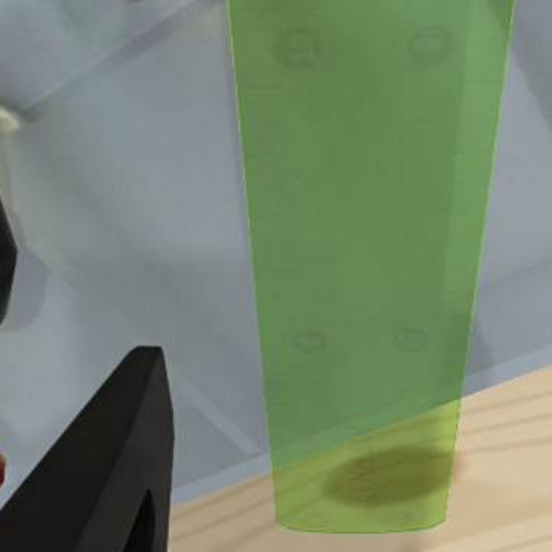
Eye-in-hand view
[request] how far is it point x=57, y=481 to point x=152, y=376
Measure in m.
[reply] approximately 0.020 m
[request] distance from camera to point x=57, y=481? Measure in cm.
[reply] approximately 6.9 cm
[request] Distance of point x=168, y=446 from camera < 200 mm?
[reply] yes
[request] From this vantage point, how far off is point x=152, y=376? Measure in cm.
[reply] approximately 8.8 cm
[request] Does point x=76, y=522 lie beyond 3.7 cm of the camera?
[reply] yes
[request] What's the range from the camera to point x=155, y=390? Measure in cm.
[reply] approximately 9.0 cm
